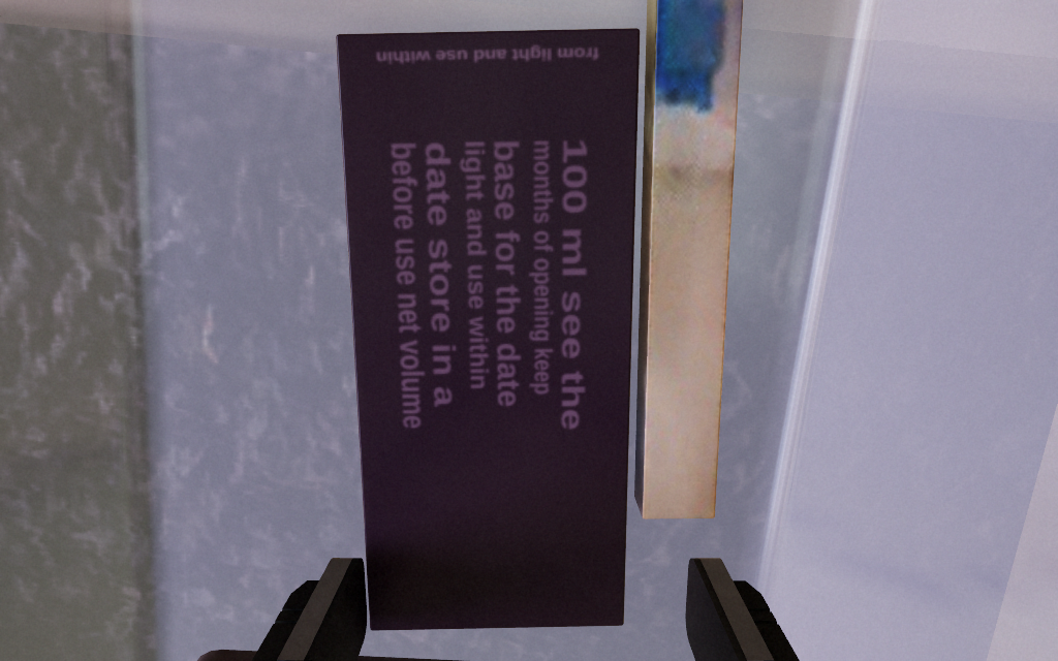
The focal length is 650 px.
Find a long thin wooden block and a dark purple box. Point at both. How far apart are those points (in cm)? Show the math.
Long thin wooden block: at (692, 31), depth ≈ 13.5 cm
Dark purple box: at (498, 142), depth ≈ 14.0 cm
Difference in the image plane ≈ 4.6 cm
Depth difference = 14.0 − 13.5 = 0.5 cm
Straight-line distance = √(difference in the image plane² + depth difference²) = √(4.6² + 0.5²) = 4.6 cm
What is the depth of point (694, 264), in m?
0.146
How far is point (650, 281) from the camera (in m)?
0.147
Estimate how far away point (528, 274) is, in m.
0.146
